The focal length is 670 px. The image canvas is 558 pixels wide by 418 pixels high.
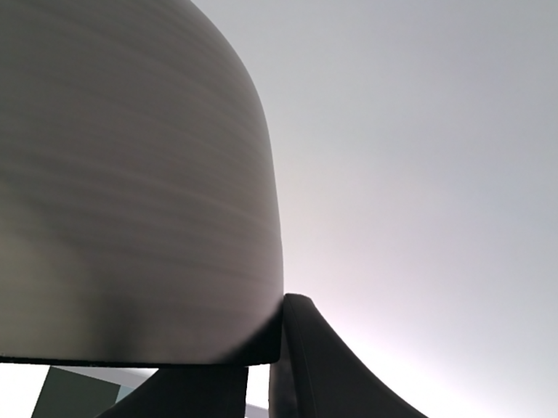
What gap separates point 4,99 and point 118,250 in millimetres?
18

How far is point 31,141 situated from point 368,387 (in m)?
0.050

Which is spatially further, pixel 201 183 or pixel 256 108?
pixel 256 108

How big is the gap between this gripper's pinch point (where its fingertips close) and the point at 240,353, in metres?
0.041

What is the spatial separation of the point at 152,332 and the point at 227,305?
13mm

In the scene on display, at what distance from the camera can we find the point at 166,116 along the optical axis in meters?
0.075

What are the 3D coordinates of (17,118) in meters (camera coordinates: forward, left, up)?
(0.061, 0.024, 0.008)

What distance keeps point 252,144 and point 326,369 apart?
0.106 feet

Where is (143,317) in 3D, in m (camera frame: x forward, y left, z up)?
(0.068, 0.014, -0.011)

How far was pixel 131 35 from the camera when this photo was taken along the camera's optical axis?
74 millimetres

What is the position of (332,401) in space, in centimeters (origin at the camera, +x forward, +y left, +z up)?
(8.0, -0.6, -2.3)

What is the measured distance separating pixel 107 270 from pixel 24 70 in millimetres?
20

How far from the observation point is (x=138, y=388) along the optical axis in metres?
0.082

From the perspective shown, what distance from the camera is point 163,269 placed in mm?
70

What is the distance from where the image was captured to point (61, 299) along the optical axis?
0.200ft

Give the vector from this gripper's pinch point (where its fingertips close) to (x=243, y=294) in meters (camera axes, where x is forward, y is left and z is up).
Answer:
(-0.040, 0.001, 0.013)

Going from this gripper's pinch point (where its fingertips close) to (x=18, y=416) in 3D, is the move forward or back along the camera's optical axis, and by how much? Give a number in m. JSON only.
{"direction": "forward", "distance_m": 1.522}

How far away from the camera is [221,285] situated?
0.079 metres

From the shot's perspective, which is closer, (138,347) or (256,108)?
(138,347)

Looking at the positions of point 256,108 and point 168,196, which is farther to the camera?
point 256,108

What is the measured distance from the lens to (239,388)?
8.4 centimetres

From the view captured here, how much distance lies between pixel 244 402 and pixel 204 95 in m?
0.038

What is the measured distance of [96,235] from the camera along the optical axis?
0.211 feet

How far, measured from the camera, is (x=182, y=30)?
0.269ft
